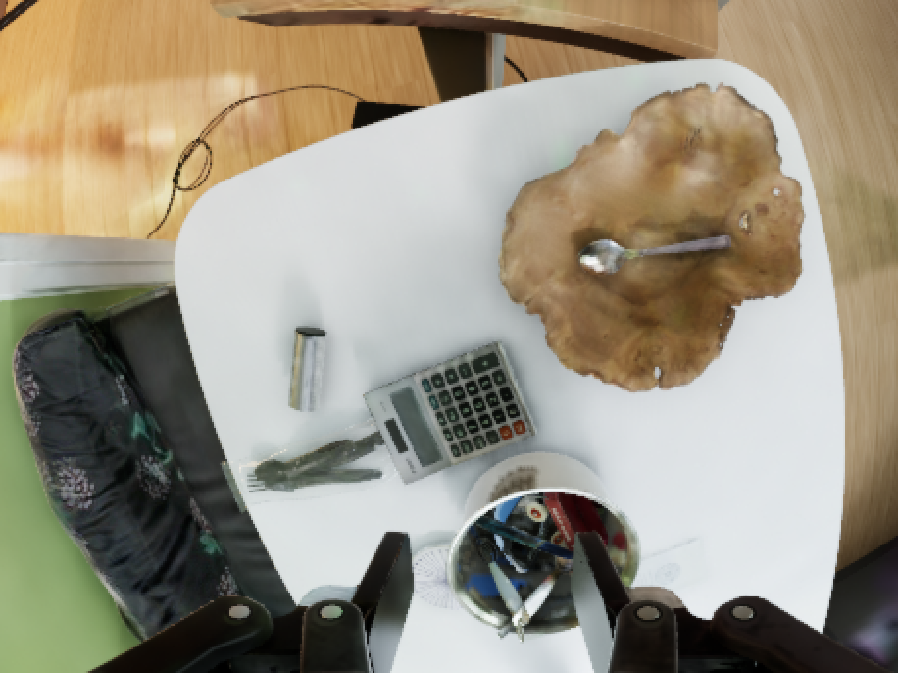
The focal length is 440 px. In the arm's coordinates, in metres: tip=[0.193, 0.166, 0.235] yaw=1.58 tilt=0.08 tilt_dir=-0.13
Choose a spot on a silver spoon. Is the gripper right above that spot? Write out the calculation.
Silver spoon: at (593, 258)
Going straight down, the gripper lands at: (497, 356)
Offset right in the picture ≈ 0.089 m
Offset up in the picture ≈ 0.093 m
Picture right, in the arm's axes = (cos(yaw), sin(yaw)) = (cos(1.58), sin(1.58)) = (-0.009, 1.000)
Picture up, in the arm's axes = (-sin(yaw), cos(yaw)) = (-1.000, -0.009)
Move = offset right × picture right + offset up × picture up = 0.089 × (-0.009, 1.000) + 0.093 × (-1.000, -0.009) = (-0.094, 0.088) m
Target = tip + move = (0.193, 0.166) + (-0.094, 0.088) = (0.099, 0.254) m
Length of the move = √((-0.094)² + 0.088²) = 0.129 m
Lined up (within 0.02 m)? 0.129 ≥ 0.02, so no
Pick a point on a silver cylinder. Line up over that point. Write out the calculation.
Silver cylinder: at (300, 375)
Going straight down, the gripper lands at: (497, 356)
Offset right in the picture ≈ -0.191 m
Offset up in the picture ≈ -0.019 m
Picture right, in the arm's axes = (cos(yaw), sin(yaw)) = (cos(1.58), sin(1.58)) = (-0.009, 1.000)
Picture up, in the arm's axes = (-sin(yaw), cos(yaw)) = (-1.000, -0.009)
Move = offset right × picture right + offset up × picture up = -0.191 × (-0.009, 1.000) + (-0.019) × (-1.000, -0.009) = (0.021, -0.191) m
Target = tip + move = (0.193, 0.166) + (0.021, -0.191) = (0.214, -0.025) m
Length of the move = √(0.021² + (-0.191)²) = 0.192 m
Already lined up (within 0.02 m)? 0.192 ≥ 0.02, so no
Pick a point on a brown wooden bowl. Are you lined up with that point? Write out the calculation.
Brown wooden bowl: at (714, 146)
Going straight down, the gripper lands at: (497, 356)
Offset right in the picture ≈ 0.207 m
Offset up in the picture ≈ 0.203 m
Picture right, in the arm's axes = (cos(yaw), sin(yaw)) = (cos(1.58), sin(1.58)) = (-0.009, 1.000)
Picture up, in the arm's axes = (-sin(yaw), cos(yaw)) = (-1.000, -0.009)
Move = offset right × picture right + offset up × picture up = 0.207 × (-0.009, 1.000) + 0.203 × (-1.000, -0.009) = (-0.205, 0.205) m
Target = tip + move = (0.193, 0.166) + (-0.205, 0.205) = (-0.012, 0.371) m
Length of the move = √((-0.205)² + 0.205²) = 0.290 m
Lined up (within 0.02 m)? 0.290 ≥ 0.02, so no
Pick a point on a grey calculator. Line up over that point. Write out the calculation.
Grey calculator: at (442, 403)
Going straight down, the gripper lands at: (497, 356)
Offset right in the picture ≈ -0.053 m
Offset up in the picture ≈ -0.046 m
Picture right, in the arm's axes = (cos(yaw), sin(yaw)) = (cos(1.58), sin(1.58)) = (-0.009, 1.000)
Picture up, in the arm's axes = (-sin(yaw), cos(yaw)) = (-1.000, -0.009)
Move = offset right × picture right + offset up × picture up = -0.053 × (-0.009, 1.000) + (-0.046) × (-1.000, -0.009) = (0.046, -0.053) m
Target = tip + move = (0.193, 0.166) + (0.046, -0.053) = (0.239, 0.113) m
Length of the move = √(0.046² + (-0.053)²) = 0.070 m
Already lined up (within 0.02 m)? 0.070 ≥ 0.02, so no
